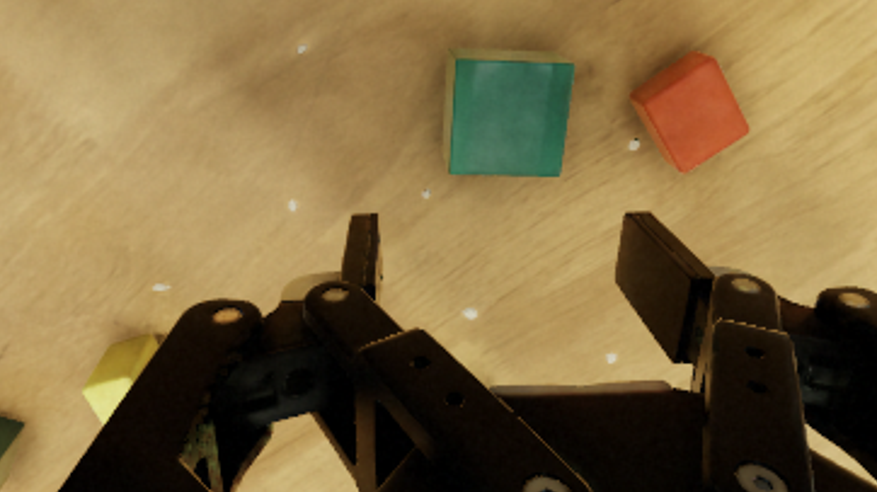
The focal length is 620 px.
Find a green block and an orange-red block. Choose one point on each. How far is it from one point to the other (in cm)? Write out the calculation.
Green block: pixel (517, 127), depth ~ 20.1 cm
Orange-red block: pixel (689, 119), depth ~ 21.5 cm
Offset in the image plane ~ 6.1 cm
Depth offset = 21.5 - 20.1 = 1.4 cm
Distance = sqrt(offset in the image plane**2 + depth offset**2) = sqrt(6.1**2 + 1.4**2) = 6.3 cm
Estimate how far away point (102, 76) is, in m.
0.208
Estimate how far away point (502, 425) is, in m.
0.079
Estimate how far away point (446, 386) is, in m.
0.085
